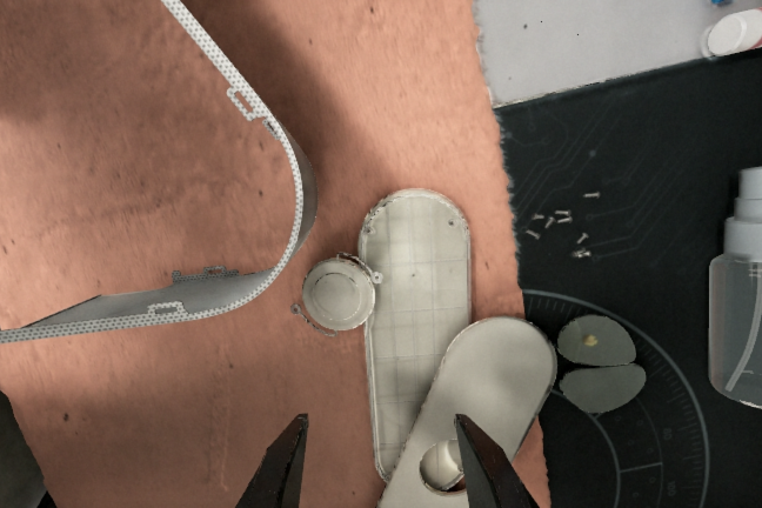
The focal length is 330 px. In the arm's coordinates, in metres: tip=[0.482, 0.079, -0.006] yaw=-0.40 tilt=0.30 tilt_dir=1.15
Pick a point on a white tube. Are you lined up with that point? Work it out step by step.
White tube: at (761, 28)
Where the gripper would land: (376, 348)
Gap right in the picture ≈ 0.157 m
Gap up in the picture ≈ 0.146 m
Picture right, in the arm's axes = (cos(yaw), sin(yaw)) = (cos(-0.40), sin(-0.40)) = (0.921, -0.389)
Picture up, in the arm's axes = (-sin(yaw), cos(yaw)) = (0.389, 0.921)
Move = gap right * picture right + gap up * picture up = 0.157 * (0.921, -0.389) + 0.146 * (0.389, 0.921) = (0.201, 0.073) m
Goal = tip + move = (0.482, 0.079) + (0.201, 0.073) = (0.683, 0.152) m
Length of the move = sqrt(0.201^2 + 0.073^2) = 0.214 m
Lined up (within 0.02 m)? 0.214 >= 0.02, so no
